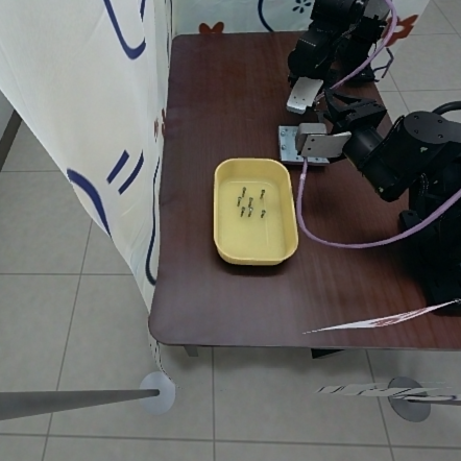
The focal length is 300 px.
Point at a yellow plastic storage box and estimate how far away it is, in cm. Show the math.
Pixel: (272, 245)
Opposite edges: (214, 211), (295, 211)
Apparent span = 295 - 214 = 81 px
Actual span ~ 16.1 cm
Distance from the camera = focal length * actual span / apparent span = 300 * 16.1 / 81 = 59.6 cm
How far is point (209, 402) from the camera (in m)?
1.130
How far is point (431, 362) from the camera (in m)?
1.162
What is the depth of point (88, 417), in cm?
112.2
